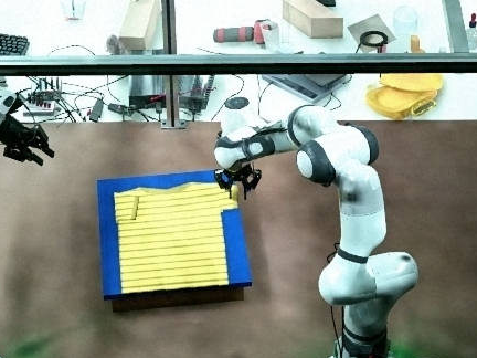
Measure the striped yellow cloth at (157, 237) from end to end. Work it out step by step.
Actual size ~ 29.9 cm
Edges: (118, 241), (222, 232)
Apparent size = sqrt((222 - 118)**2 + (241 - 232)**2) = 104 px
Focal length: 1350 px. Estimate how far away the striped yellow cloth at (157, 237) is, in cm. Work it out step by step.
Depth = focal length * actual size / apparent size = 1350 * 29.9 / 104 = 388.1 cm
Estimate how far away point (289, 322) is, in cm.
374.9
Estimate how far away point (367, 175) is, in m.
3.285
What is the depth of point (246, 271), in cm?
375.9
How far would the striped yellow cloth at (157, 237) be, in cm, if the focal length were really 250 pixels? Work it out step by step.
Depth = focal length * actual size / apparent size = 250 * 29.9 / 104 = 71.9 cm
